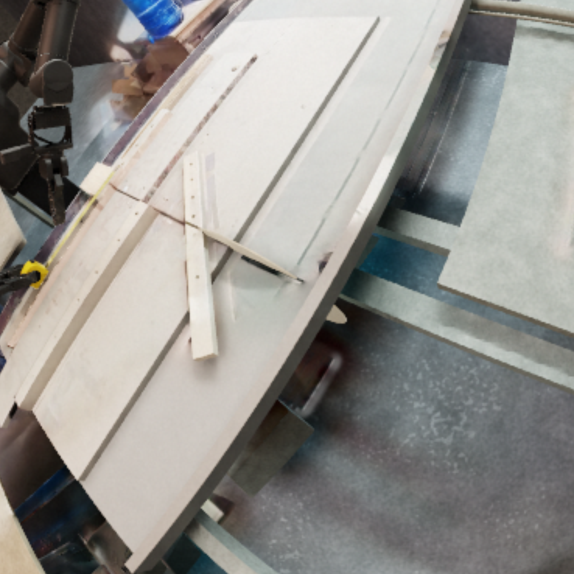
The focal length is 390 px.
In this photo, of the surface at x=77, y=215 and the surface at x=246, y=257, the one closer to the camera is the surface at x=246, y=257.
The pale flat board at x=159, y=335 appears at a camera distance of 0.664 m.
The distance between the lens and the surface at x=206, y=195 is 0.759 m.
